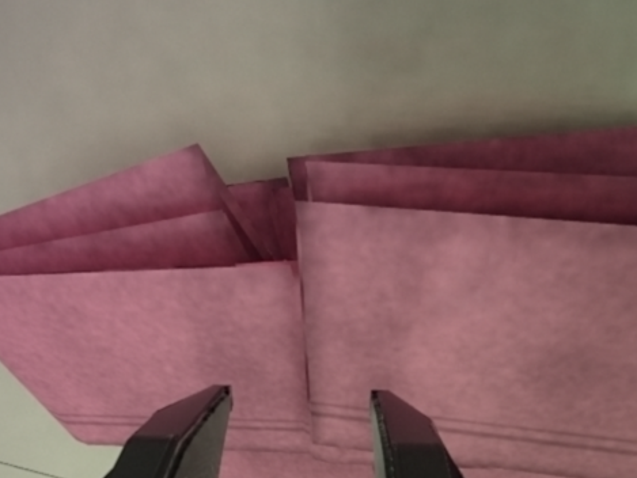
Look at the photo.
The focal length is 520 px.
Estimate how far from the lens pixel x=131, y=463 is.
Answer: 6.9 cm.
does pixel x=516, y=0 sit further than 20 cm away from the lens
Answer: Nope.
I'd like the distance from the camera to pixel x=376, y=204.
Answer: 10.1 cm.
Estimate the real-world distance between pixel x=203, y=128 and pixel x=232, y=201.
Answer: 4.0 cm.
